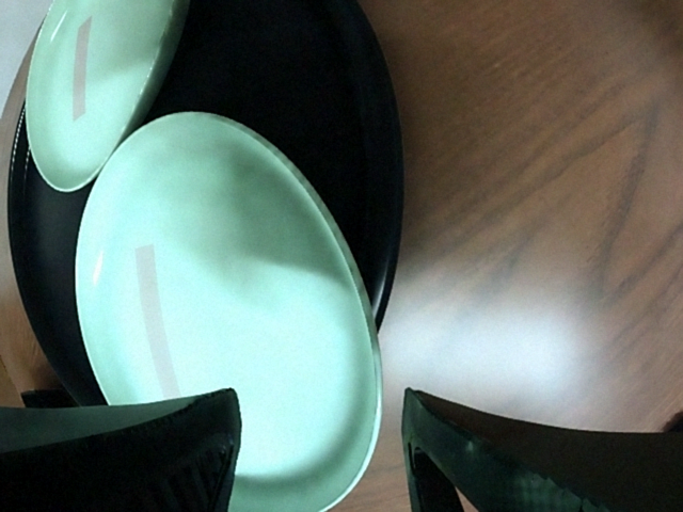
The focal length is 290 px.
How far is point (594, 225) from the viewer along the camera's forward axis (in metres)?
0.093

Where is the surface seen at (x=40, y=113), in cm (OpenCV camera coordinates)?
(-24.0, -11.4, 12.5)

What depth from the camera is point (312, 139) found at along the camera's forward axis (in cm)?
10.8

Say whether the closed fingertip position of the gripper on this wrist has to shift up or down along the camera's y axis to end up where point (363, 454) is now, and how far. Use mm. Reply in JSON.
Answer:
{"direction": "down", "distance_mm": 21}

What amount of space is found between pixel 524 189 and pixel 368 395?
3.72 inches

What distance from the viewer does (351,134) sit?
10.5cm

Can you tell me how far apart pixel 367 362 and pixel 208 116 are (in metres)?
0.093

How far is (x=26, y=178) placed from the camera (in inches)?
6.49

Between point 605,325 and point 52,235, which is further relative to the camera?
point 52,235

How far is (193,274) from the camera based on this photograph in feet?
0.366

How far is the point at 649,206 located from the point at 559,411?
11.1 centimetres

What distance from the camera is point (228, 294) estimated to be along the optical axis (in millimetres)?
106

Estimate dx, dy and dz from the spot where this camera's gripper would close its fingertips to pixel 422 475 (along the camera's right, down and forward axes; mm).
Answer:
(21, 5, -18)

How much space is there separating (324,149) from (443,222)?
0.174 feet

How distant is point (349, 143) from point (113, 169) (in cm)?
11.8

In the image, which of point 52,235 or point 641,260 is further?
point 52,235

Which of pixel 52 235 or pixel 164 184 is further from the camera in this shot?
pixel 52 235

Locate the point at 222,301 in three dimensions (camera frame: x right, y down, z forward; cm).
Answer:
(-4.6, 1.8, 10.7)

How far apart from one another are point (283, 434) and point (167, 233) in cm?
10.1

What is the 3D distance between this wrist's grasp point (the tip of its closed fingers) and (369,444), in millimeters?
20

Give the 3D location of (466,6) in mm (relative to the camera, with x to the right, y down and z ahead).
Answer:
(55, -109, 88)

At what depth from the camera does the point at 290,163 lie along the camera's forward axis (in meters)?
0.074

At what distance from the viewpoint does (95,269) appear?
0.450 ft

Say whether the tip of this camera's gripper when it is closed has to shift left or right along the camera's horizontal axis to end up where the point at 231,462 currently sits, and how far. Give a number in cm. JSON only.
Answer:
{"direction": "left", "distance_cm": 1.9}

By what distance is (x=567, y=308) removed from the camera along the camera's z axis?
0.101 m
